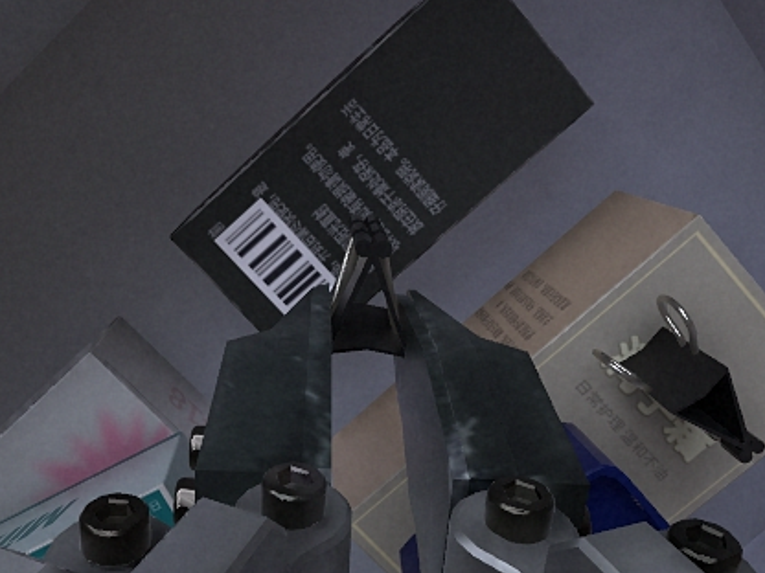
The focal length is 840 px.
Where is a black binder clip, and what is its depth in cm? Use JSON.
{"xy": [366, 252], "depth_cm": 11.2}
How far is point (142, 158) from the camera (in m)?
0.20
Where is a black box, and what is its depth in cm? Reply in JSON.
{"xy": [445, 72], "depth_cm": 16.1}
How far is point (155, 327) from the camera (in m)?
0.21
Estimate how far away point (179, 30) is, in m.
0.19
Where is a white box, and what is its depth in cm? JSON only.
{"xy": [127, 381], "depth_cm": 18.1}
